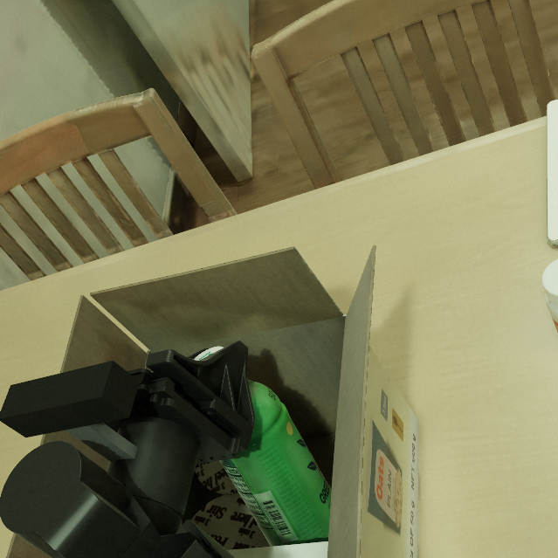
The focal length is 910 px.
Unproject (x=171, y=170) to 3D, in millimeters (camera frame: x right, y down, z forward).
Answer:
(-293, -296, 2492)

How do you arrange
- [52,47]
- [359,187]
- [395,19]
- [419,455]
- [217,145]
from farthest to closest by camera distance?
[217,145] > [52,47] > [395,19] > [359,187] > [419,455]

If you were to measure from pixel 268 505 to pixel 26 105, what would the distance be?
1.435m

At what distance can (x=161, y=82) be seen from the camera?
8.482 ft

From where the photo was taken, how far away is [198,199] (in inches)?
54.39

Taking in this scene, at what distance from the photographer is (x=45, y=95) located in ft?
6.580

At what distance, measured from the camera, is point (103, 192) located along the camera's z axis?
4.631ft

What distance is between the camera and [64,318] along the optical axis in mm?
1228

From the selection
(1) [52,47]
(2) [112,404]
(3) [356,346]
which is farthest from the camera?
(1) [52,47]

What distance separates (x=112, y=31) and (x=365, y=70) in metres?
1.307

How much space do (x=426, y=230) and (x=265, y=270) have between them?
0.371m

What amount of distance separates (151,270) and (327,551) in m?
0.632

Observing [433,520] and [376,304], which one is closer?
[433,520]

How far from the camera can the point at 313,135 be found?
1.310 m

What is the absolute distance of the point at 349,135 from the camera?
7.886 feet

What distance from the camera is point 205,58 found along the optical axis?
2.400 meters

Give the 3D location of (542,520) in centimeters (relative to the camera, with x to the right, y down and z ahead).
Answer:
(22.6, 20.7, 78.1)

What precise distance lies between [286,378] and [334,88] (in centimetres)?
182.2

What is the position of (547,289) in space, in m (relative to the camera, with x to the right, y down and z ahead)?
(0.238, 0.009, 0.809)

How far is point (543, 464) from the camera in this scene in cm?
81.1

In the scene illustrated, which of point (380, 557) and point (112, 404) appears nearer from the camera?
point (112, 404)

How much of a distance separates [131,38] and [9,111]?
707mm

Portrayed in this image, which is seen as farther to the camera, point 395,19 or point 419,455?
point 395,19
